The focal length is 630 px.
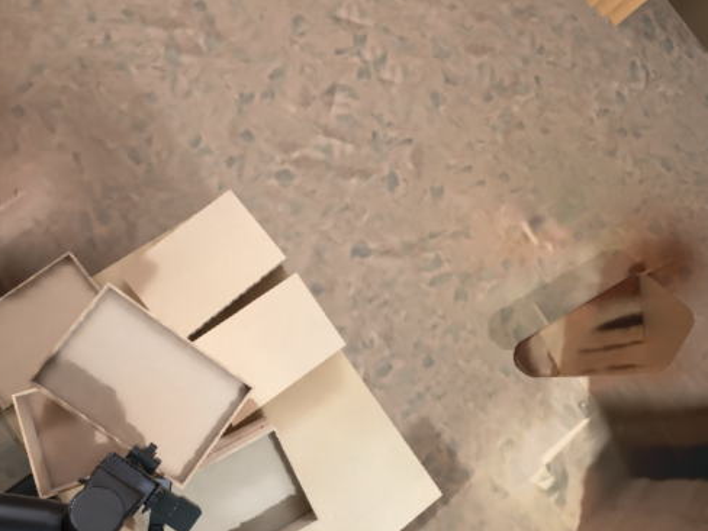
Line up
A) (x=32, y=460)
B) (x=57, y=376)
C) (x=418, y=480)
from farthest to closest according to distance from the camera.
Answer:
(x=418, y=480), (x=32, y=460), (x=57, y=376)

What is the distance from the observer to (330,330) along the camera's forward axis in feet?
5.47

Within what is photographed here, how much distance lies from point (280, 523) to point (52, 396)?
60.8 cm

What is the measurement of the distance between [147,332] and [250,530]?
551 millimetres

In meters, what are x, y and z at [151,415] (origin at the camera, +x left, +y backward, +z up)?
(0.393, -1.220, -0.291)

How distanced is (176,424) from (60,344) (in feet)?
0.87

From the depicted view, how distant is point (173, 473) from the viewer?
1.21 metres

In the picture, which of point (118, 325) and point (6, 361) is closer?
point (118, 325)

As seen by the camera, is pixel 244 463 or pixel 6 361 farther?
pixel 6 361

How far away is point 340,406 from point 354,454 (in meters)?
0.14

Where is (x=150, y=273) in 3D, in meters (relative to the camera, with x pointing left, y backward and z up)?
(0.516, -1.592, -0.020)

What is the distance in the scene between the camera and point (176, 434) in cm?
122.4

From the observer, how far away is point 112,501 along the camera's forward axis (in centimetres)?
85.4

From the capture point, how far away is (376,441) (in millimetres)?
1755

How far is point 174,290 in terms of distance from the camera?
1599 millimetres

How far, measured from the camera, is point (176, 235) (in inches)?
63.74

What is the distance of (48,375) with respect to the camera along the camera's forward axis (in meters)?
1.19
